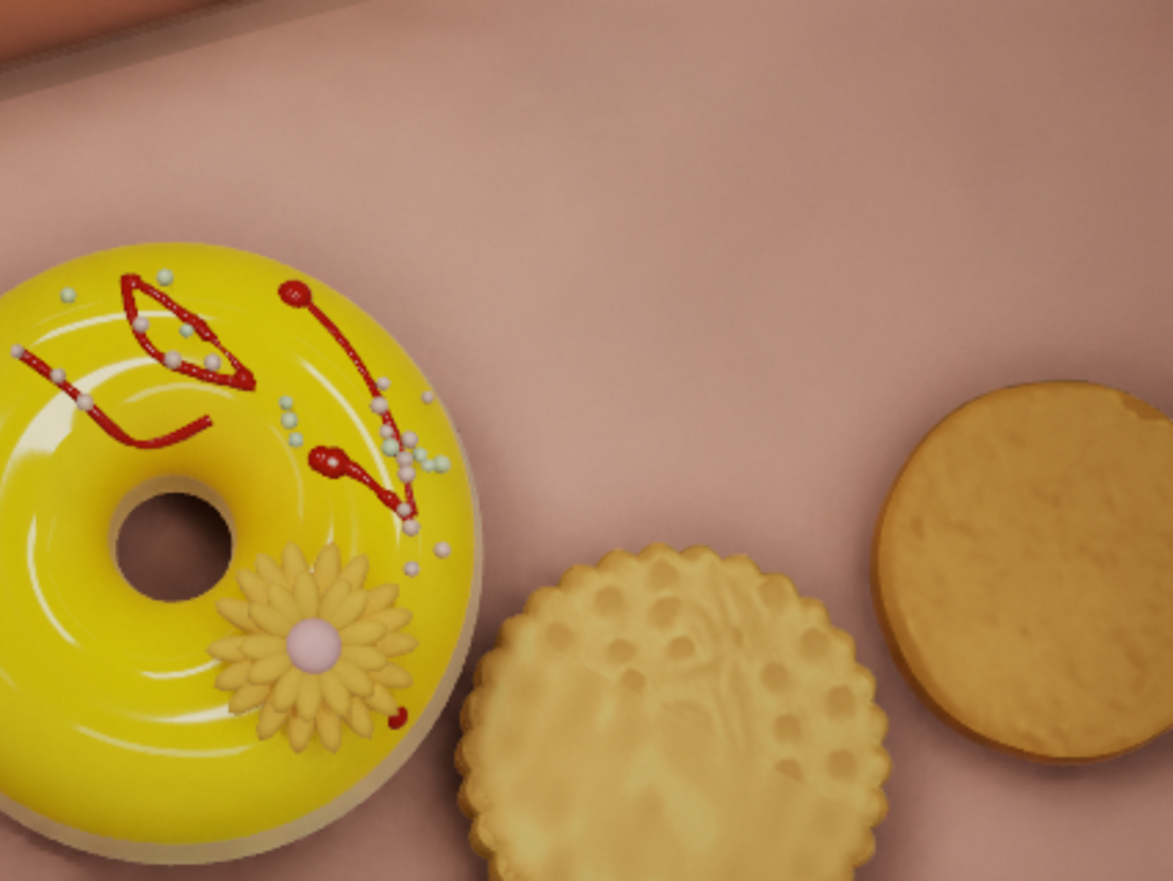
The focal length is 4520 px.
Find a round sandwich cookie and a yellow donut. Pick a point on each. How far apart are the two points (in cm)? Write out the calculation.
Round sandwich cookie: pixel (717, 744), depth: about 49.4 cm
Yellow donut: pixel (389, 538), depth: about 47.8 cm
Difference across the image: about 4.2 cm
Depth difference = 49.4 - 47.8 = 1.6 cm
Total distance = sqrt(difference across the image^2 + depth difference^2) = sqrt(4.2^2 + 1.6^2) = 4.5 cm
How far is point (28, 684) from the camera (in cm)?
47.4
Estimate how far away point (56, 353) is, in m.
0.479
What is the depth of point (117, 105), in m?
0.516
